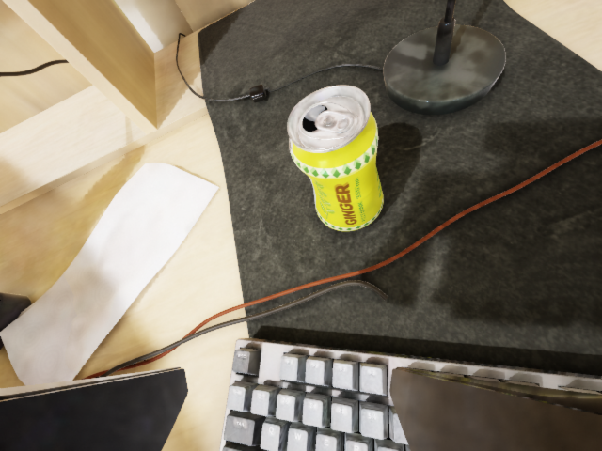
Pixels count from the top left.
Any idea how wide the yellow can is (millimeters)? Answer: 53
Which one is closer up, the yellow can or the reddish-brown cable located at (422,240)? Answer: yellow can
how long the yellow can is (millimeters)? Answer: 116
